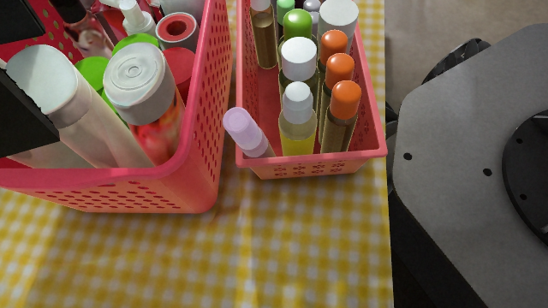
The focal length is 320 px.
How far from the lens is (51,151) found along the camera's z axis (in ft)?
0.748

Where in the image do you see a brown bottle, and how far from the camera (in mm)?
[267, 46], 380 mm

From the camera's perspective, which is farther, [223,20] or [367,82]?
[223,20]

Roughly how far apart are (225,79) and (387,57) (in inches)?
28.52

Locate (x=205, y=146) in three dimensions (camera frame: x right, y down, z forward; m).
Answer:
(-0.059, -0.006, 0.284)

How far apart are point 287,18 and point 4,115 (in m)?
0.215

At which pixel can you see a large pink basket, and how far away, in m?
[199, 180], 0.270 m

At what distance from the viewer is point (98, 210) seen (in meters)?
0.335

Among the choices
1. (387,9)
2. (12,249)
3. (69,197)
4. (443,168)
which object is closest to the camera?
(69,197)

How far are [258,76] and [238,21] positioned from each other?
0.256 feet

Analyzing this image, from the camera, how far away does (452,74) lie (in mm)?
542

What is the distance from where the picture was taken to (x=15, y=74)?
18.4 cm

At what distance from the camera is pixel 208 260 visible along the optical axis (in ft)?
1.042

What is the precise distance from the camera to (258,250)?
319 millimetres

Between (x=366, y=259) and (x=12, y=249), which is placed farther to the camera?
(x=12, y=249)

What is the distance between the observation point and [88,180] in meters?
0.204

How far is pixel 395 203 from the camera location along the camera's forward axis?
2.006 feet

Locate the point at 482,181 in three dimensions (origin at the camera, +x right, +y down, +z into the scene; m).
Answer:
(0.293, 0.039, 0.456)

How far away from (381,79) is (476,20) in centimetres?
83.3
